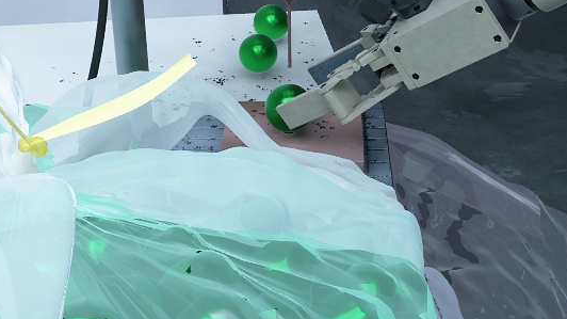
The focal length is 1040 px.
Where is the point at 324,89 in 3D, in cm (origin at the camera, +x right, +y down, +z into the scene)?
(2.9, -4.9, 72.9)

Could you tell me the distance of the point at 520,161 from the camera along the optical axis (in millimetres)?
2277

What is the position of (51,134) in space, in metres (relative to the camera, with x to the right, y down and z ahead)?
(-0.117, -0.012, 0.524)

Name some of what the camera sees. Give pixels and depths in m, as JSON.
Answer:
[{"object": "green bauble", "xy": [256, 54], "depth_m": 0.998}]

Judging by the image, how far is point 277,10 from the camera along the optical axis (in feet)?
3.541

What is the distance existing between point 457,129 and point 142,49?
5.612 ft

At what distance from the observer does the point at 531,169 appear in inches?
88.43

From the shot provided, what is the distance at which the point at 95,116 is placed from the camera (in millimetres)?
546

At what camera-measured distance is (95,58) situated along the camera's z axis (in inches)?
28.18

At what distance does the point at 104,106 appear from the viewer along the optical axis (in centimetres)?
55.2

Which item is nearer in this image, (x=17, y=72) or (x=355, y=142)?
(x=355, y=142)

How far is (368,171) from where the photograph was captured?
0.789 meters

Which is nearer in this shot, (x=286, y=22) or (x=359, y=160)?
(x=359, y=160)

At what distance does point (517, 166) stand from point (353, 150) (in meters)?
1.528

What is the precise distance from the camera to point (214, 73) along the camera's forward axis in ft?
3.363

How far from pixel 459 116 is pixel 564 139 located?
0.828ft

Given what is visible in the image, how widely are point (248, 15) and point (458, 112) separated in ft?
4.635

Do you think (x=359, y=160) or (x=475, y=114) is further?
(x=475, y=114)
